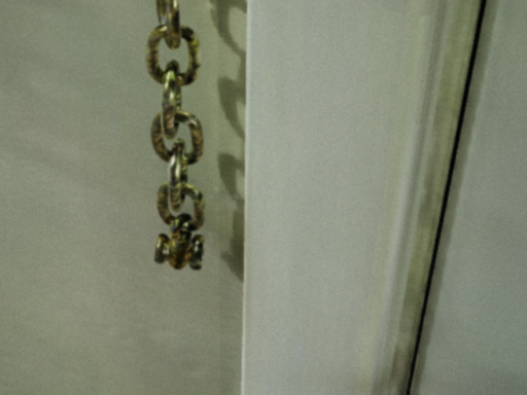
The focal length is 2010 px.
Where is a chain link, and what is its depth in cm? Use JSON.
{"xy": [185, 246], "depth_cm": 57.0}
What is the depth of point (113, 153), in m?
0.575
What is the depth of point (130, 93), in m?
0.541
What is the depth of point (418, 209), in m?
0.521
